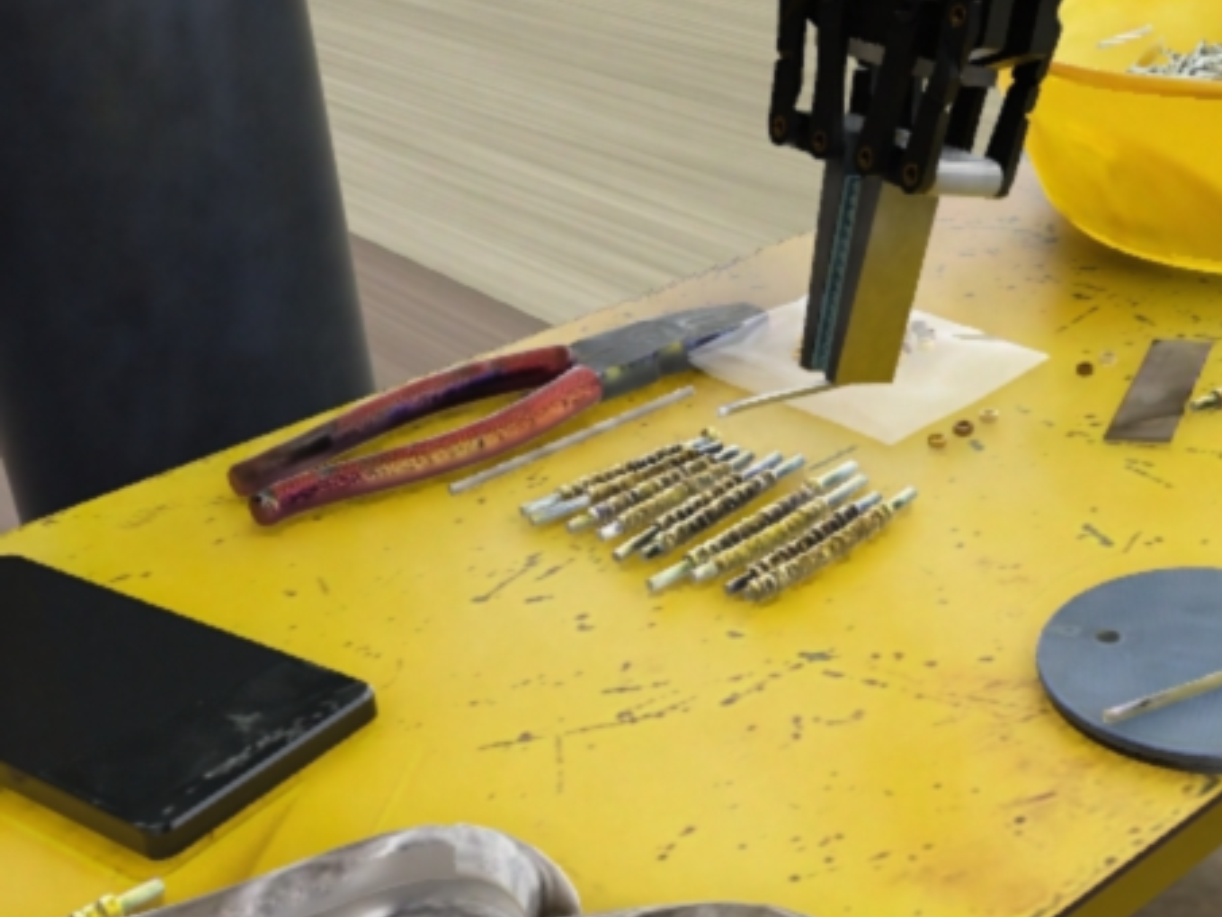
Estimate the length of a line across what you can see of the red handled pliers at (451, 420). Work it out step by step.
True size ~ 18.3 cm
Edges: (234, 493), (742, 323)
Size in pixels = sqrt((742 - 234)**2 + (493 - 323)**2) = 536 px
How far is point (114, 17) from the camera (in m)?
0.674
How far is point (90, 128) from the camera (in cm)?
68.7
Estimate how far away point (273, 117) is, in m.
0.730
